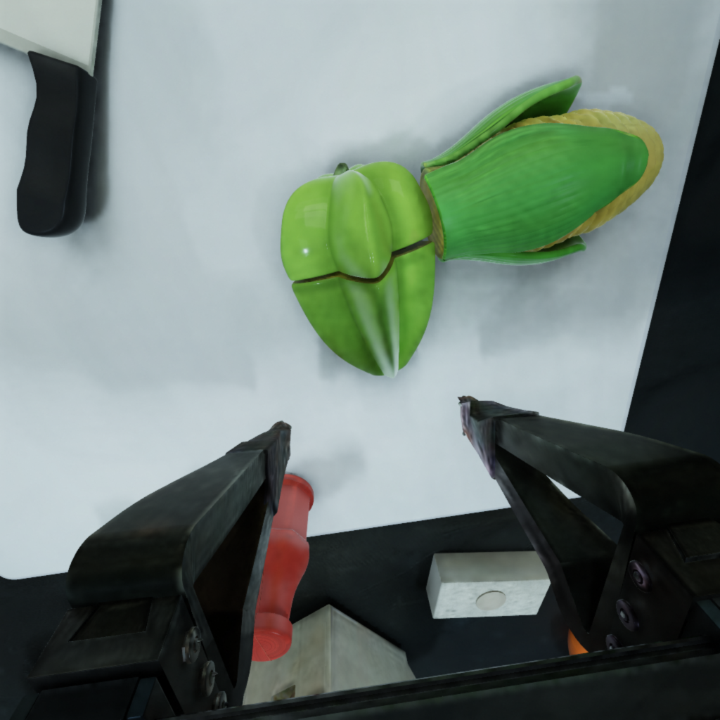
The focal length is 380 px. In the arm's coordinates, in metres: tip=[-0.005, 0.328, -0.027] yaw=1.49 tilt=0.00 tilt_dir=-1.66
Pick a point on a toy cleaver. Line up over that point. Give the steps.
Toy cleaver: at (67, 46)
Where the gripper would land: (367, 376)
Error right in the picture: about -0.080 m
Error up in the picture: about 0.127 m
Picture right, in the arm's axes = (cos(yaw), sin(yaw)) = (cos(1.49), sin(1.49)) = (0.081, 0.997)
Picture up, in the arm's axes = (-sin(yaw), cos(yaw)) = (-0.997, 0.081)
Move = error right * picture right + error up * picture up = -0.080 * (0.081, 0.997) + 0.127 * (-0.997, 0.081) = (-0.133, -0.069) m
Target = tip + move = (-0.005, 0.328) + (-0.133, -0.069) = (-0.138, 0.259) m
Distance to move = sqrt((-0.133)^2 + (-0.069)^2) = 0.150 m
Lined up already (within 0.02 m)? 0.150 >= 0.02, so no
